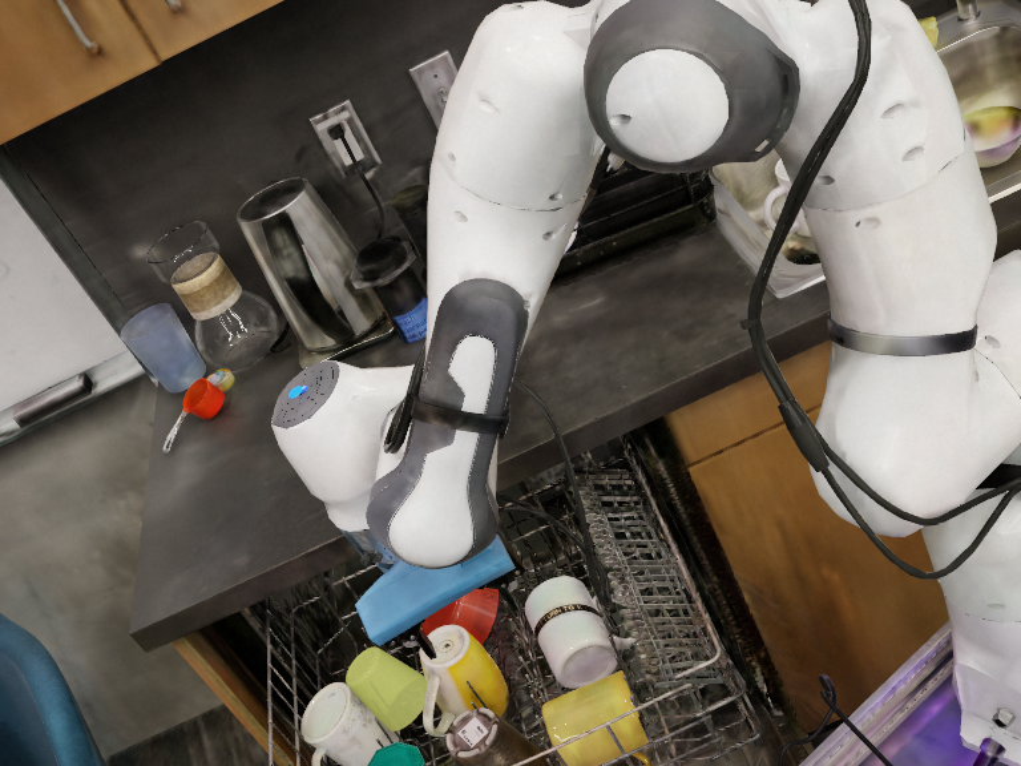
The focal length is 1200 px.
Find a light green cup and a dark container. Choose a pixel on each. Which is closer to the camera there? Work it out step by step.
Light green cup: at (382, 684), depth ~ 143.2 cm
Dark container: at (402, 307), depth ~ 167.9 cm
Compare the depths: 143.2 < 167.9
Closer: light green cup
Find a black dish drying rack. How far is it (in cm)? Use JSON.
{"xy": [685, 221], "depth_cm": 161.0}
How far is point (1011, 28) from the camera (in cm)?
171.4
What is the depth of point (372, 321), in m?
1.75
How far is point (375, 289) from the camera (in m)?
1.67
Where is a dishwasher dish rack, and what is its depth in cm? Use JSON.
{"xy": [504, 646], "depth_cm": 158.6}
